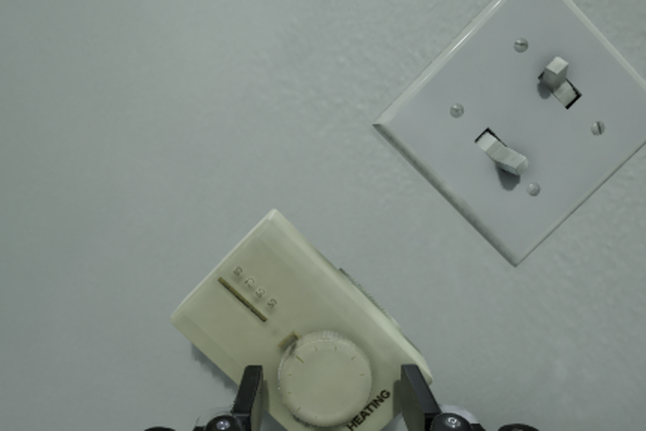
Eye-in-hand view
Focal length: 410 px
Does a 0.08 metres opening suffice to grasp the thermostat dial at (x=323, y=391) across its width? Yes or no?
Yes.
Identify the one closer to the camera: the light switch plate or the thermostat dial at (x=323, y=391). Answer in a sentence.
Of the light switch plate and the thermostat dial at (x=323, y=391), nearest the camera position is the thermostat dial.
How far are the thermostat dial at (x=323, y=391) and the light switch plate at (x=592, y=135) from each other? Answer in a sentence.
The Euclidean distance from the thermostat dial at (x=323, y=391) to the light switch plate at (x=592, y=135) measures 0.191 metres.
